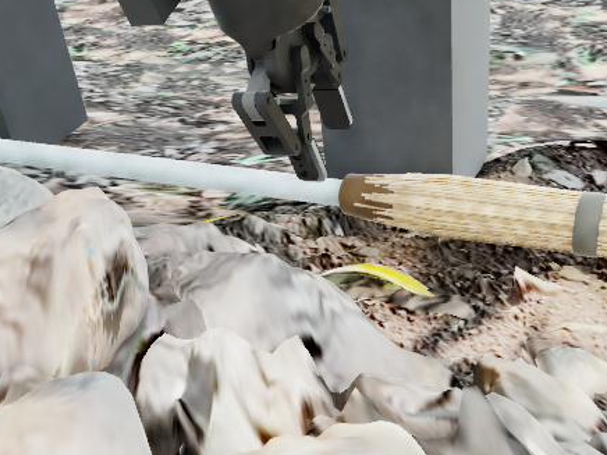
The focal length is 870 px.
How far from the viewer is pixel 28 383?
0.461 meters

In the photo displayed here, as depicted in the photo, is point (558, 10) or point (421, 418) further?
point (558, 10)

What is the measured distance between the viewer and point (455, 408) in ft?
1.482

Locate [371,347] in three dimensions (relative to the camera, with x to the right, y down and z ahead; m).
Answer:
(0.045, 0.080, 0.573)

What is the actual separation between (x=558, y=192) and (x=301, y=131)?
253 millimetres

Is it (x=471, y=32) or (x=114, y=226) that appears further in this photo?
(x=471, y=32)

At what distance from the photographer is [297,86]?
599 millimetres

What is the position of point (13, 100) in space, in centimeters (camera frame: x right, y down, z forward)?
(-34.9, -15.2, 110.4)

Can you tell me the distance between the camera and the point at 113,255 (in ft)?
1.690

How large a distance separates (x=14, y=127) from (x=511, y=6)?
1287 mm

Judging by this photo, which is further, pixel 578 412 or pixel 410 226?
pixel 410 226

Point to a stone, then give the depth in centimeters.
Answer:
(22, 312), 48.2 centimeters

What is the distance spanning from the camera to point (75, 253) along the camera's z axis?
49.7cm

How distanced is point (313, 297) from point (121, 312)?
12.6 cm

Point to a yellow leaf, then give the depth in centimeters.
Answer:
[376, 273], 75.1 centimeters

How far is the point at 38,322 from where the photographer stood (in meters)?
0.479

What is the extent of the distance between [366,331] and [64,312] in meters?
0.198

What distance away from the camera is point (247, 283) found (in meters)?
0.561

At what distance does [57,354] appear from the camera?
1.562 feet
